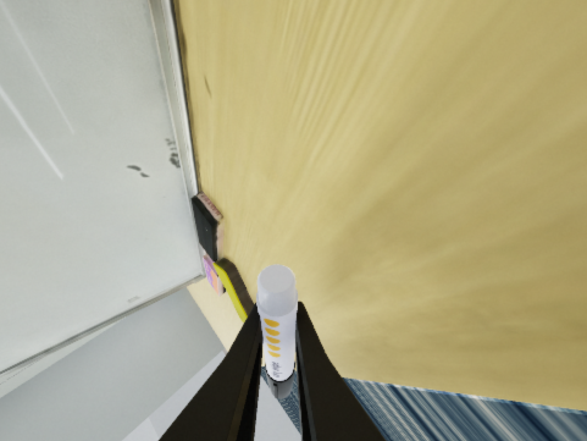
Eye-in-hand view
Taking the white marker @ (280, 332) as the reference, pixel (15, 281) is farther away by 15.4 centimetres.
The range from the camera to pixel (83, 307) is 36.9 centimetres.
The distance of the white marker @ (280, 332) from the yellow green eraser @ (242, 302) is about 31.2 centimetres.
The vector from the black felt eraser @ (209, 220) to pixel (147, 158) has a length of 9.9 centimetres.
